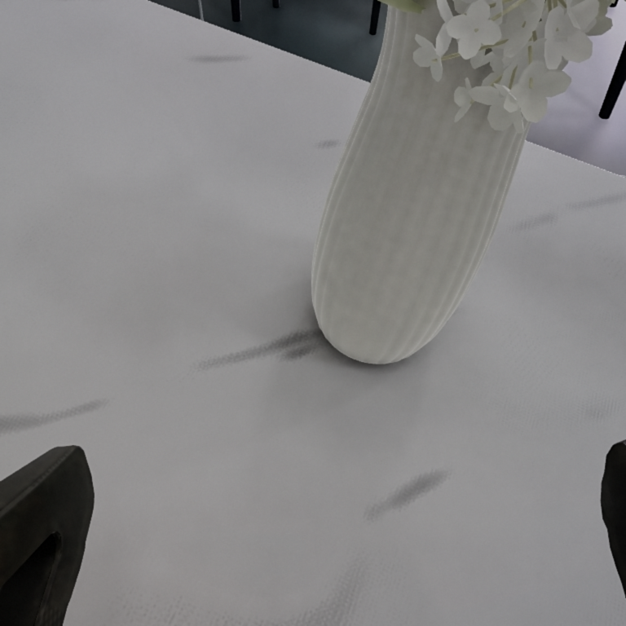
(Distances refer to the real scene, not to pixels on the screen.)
A straight line from point column 9, row 378 to point column 359, row 188 would be 0.241 meters long.
The camera is separated from point column 34, row 232 by 0.398 meters.
The distance from point column 105, row 261 to point column 34, row 232 is 0.057 meters.
Measured from the camera, the farther of point column 359, row 188 and point column 253, row 124 is point column 253, row 124.
From the viewpoint of this photo, point column 166, row 162 is 0.447 meters away.
Relative to the camera, point column 9, row 378 sits at a depth of 0.341 meters.
The actual distance between point column 144, row 488 and point column 166, row 162 is close to 0.255 meters.
